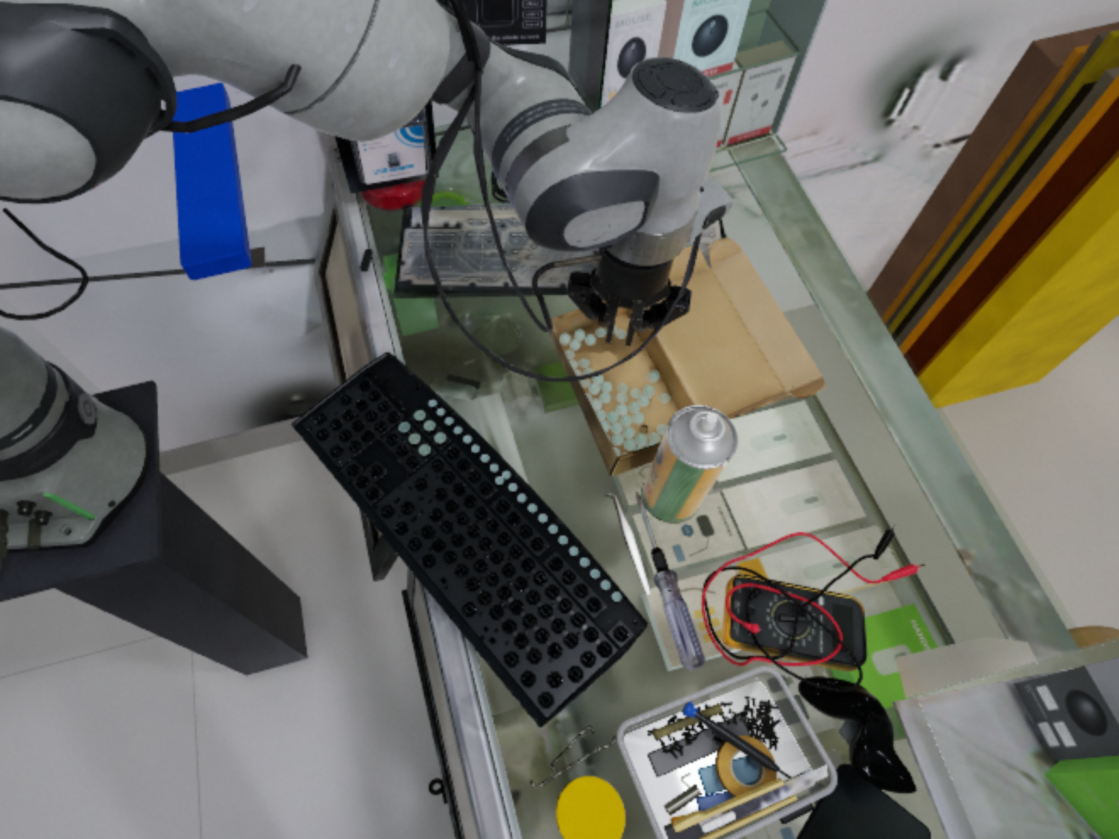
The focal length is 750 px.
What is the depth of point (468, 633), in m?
0.760
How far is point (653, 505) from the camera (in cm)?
80.0
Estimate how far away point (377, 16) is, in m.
0.402
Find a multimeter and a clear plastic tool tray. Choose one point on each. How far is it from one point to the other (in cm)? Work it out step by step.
Multimeter: at (762, 607), depth ≈ 73.8 cm
Clear plastic tool tray: at (797, 751), depth ≈ 69.8 cm
Difference across the image ≈ 12.2 cm
Depth difference = 73.8 - 69.8 = 4.0 cm
Distance = sqrt(difference across the image^2 + depth difference^2) = sqrt(12.2^2 + 4.0^2) = 12.8 cm
